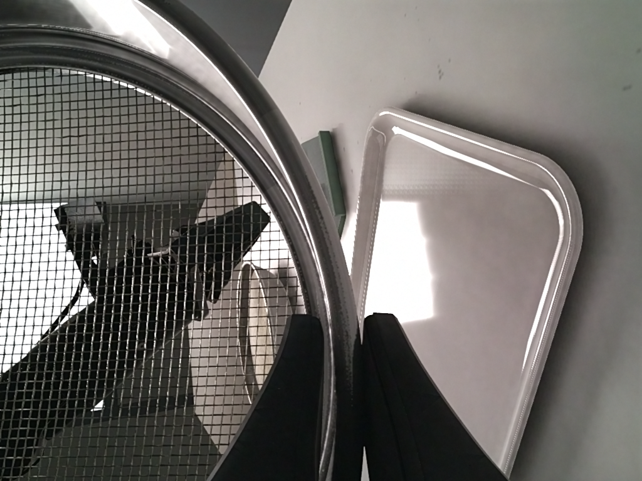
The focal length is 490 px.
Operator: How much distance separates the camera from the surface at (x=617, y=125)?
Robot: 18.2 centimeters.
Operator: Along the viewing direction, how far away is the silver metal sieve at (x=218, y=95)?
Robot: 12.9 centimeters.
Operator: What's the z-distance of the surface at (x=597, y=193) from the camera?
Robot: 19.1 centimeters.
